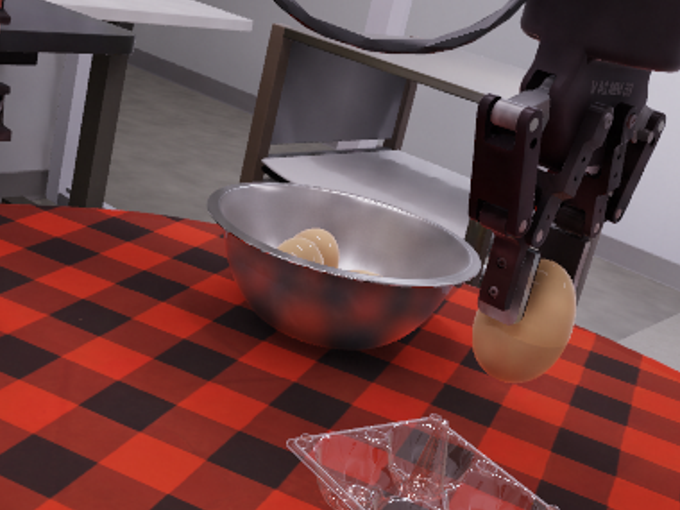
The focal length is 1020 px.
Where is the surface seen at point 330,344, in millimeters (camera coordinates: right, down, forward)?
(-7, 61, 695)

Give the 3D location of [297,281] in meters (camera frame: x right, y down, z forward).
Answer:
(-0.027, 0.017, 0.657)

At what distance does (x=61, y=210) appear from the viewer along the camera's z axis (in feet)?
2.79

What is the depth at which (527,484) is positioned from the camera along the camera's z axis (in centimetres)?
59.7

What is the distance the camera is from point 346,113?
205.0 cm

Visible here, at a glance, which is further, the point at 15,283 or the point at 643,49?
the point at 15,283

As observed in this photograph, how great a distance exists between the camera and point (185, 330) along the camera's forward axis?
68.6 cm

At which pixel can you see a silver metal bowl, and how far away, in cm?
(401, 306), 67.2 cm

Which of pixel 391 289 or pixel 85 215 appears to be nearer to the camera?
pixel 391 289

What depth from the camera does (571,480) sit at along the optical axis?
2.013ft

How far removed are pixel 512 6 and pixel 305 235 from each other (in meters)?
0.38

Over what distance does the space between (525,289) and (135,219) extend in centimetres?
49.0

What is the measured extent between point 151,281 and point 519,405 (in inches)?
11.00

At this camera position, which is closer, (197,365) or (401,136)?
(197,365)

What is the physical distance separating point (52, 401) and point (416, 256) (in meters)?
0.33

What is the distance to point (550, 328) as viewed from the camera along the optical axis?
1.538 ft

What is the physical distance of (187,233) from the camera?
869mm

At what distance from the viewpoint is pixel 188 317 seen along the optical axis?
2.318 ft
